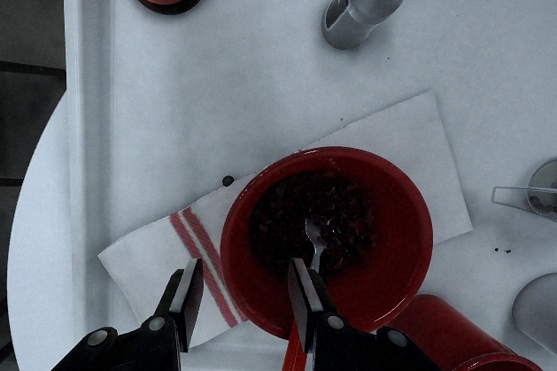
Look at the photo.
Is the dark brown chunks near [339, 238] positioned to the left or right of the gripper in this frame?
Right
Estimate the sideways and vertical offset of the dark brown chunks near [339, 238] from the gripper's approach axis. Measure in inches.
Right: 3.4 inches, down: 1.0 inches
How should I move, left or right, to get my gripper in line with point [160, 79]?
Left
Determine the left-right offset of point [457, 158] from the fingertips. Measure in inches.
Right: 8.0 inches
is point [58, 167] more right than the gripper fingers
Nope
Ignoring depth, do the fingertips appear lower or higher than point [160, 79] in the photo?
Lower
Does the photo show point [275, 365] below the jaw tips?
Yep
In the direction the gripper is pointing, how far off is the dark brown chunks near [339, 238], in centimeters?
8.0 centimeters
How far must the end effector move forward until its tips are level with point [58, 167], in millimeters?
112 millimeters
